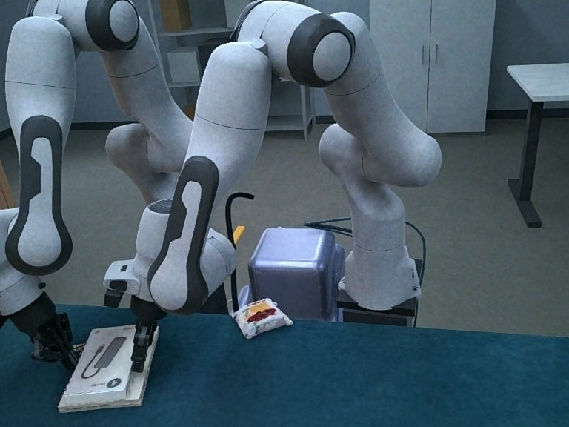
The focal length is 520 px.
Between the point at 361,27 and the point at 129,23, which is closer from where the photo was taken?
the point at 361,27

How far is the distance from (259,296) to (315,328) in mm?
277

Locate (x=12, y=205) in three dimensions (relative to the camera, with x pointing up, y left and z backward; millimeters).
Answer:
(33, 1157, -2201)

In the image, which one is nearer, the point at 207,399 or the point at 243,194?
the point at 207,399

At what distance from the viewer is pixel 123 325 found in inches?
46.08

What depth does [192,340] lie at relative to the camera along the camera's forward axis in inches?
43.36

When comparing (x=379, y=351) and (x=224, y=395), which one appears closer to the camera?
(x=224, y=395)

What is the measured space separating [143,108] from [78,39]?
198 mm

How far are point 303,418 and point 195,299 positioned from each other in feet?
0.971

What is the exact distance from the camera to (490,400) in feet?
2.923

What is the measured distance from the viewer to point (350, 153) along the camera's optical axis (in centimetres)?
101.1

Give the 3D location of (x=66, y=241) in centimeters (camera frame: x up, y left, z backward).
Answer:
(-4.6, 36.1, -85.8)

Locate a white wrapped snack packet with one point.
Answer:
(259, 320)

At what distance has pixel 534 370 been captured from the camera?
0.944 meters

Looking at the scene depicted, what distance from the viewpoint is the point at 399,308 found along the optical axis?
1.112 meters

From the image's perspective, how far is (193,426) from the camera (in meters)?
0.897

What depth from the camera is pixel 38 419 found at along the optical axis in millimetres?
942

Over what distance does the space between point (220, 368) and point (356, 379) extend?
266mm
